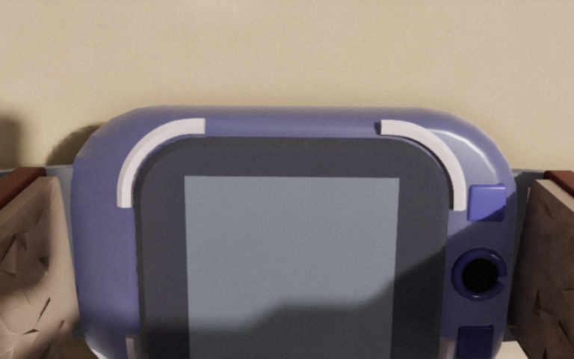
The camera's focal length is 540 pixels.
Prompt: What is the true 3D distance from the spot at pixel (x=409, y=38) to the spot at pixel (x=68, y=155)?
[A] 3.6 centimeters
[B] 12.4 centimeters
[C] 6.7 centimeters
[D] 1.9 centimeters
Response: C

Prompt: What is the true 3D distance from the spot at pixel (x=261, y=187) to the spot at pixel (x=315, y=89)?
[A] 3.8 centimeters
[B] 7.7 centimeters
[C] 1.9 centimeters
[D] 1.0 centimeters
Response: A

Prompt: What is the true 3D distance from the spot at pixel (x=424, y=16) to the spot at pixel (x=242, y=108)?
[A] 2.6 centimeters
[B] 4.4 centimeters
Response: B

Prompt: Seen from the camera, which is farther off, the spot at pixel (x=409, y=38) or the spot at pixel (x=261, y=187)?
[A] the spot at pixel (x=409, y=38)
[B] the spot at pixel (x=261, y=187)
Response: A

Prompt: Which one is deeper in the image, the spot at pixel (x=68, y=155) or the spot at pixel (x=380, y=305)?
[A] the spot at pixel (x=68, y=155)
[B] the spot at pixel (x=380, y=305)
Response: A

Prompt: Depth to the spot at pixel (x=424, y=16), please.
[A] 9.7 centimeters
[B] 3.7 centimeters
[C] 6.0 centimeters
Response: A

